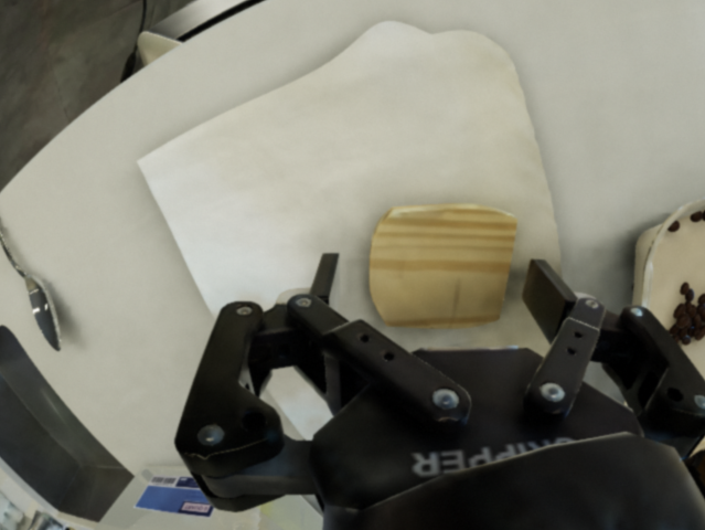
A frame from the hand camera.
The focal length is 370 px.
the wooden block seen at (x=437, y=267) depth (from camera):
7 inches
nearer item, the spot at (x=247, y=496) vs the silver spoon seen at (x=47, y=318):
the spot at (x=247, y=496)
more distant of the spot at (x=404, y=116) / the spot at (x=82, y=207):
the spot at (x=82, y=207)
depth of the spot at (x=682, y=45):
4 inches
